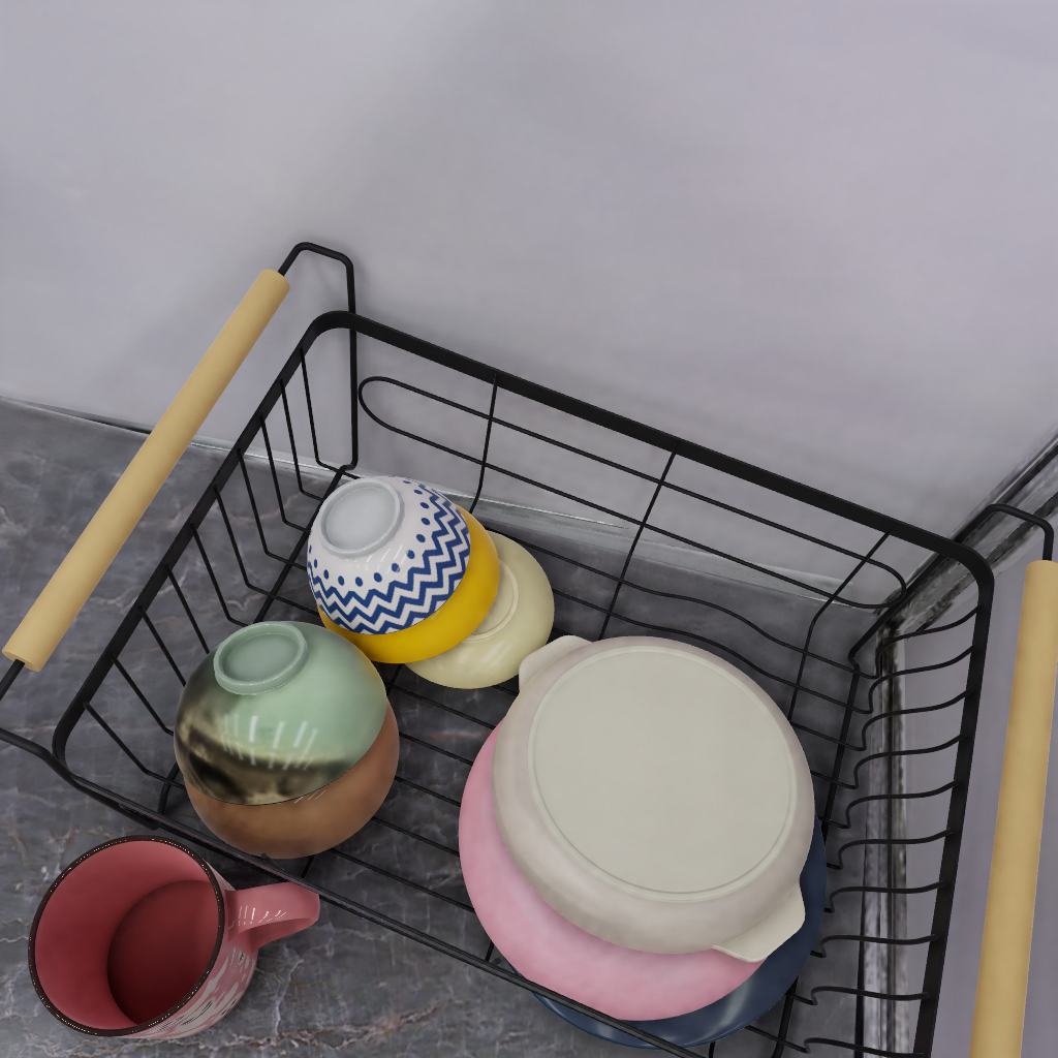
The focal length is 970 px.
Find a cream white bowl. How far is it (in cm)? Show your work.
Position in the image: (695, 781)
Opposite edges: (490, 778), (814, 810)
Span in the image = √((814 - 490)² + (810 - 778)²) = 326 px
Real span ≈ 18.5 cm
Depth = focal length · real span / span in the image = 970 · 18.5 / 326 = 55.0 cm
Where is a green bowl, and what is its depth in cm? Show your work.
Position in the image: (302, 707)
Opposite edges: (200, 791), (349, 641)
Span in the image = √((349 - 200)² + (791 - 641)²) = 211 px
Real span ≈ 11.4 cm
Depth = focal length · real span / span in the image = 970 · 11.4 / 211 = 52.4 cm
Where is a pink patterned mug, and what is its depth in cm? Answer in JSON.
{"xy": [154, 950], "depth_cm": 55.5}
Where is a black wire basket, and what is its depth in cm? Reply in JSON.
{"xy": [1004, 1037], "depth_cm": 39.2}
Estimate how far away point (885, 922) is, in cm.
64.7
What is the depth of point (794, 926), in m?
0.536
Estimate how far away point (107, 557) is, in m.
0.461
